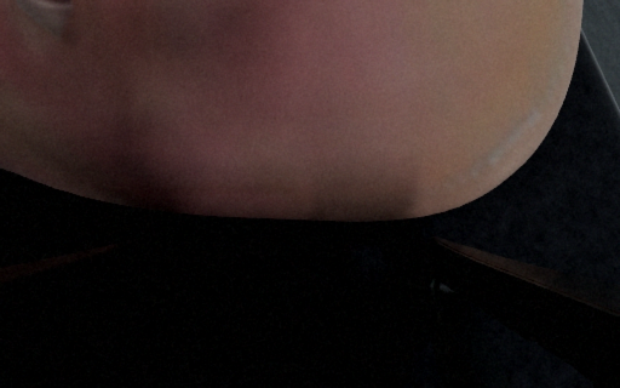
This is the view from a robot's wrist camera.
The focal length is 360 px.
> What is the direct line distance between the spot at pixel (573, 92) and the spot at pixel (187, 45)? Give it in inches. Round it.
approx. 5 inches
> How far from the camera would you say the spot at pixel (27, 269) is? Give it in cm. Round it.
approx. 6 centimetres
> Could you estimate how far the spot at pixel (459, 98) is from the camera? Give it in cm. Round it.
approx. 7 centimetres
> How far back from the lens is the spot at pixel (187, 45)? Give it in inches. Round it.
approx. 2 inches
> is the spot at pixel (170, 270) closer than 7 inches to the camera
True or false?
true
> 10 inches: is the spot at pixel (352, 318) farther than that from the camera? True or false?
false
